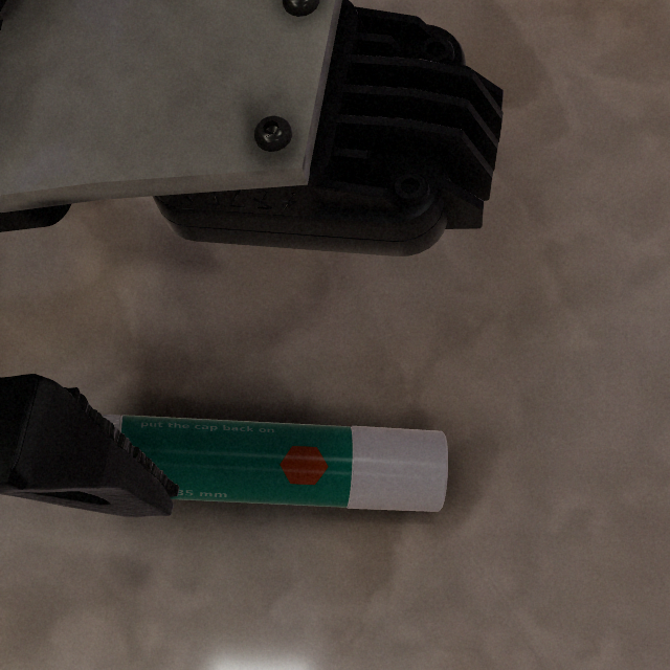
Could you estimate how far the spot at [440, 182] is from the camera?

28.2 cm

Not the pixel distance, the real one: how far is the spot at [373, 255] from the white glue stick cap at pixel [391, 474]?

6.4 cm

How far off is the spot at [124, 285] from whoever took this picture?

44.8 cm

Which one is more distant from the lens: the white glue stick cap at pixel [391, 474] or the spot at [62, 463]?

The white glue stick cap at pixel [391, 474]

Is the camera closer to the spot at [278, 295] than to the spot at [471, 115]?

No

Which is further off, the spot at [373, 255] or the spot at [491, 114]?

The spot at [373, 255]

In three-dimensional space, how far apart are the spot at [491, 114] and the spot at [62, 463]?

9.7 cm

